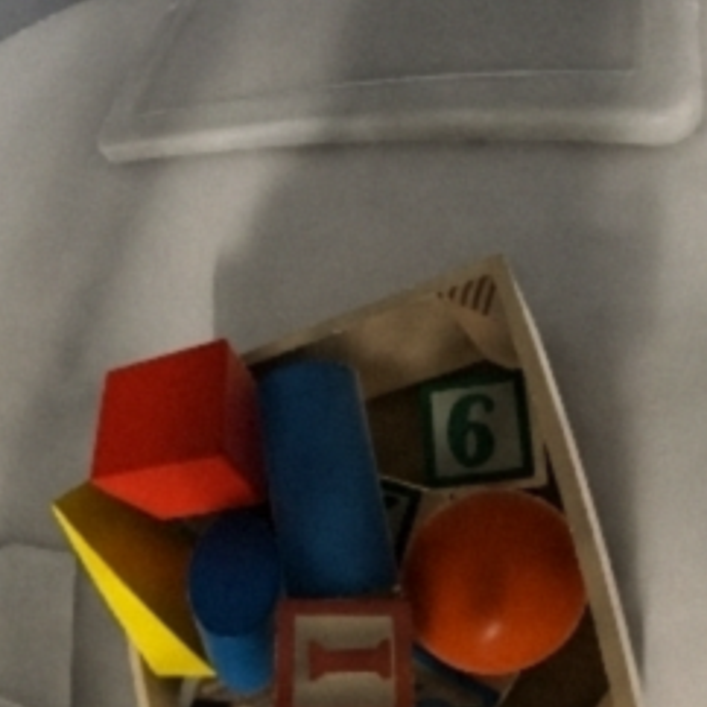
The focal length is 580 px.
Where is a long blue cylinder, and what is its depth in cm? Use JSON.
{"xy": [346, 527], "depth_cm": 12.9}
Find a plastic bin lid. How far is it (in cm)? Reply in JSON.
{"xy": [281, 45], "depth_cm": 28.1}
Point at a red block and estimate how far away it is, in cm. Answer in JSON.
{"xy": [194, 410], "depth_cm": 13.2}
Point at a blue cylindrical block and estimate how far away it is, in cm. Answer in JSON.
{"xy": [241, 606], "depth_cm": 11.8}
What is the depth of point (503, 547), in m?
0.121
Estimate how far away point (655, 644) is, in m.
0.140
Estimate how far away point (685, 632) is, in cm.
13.7
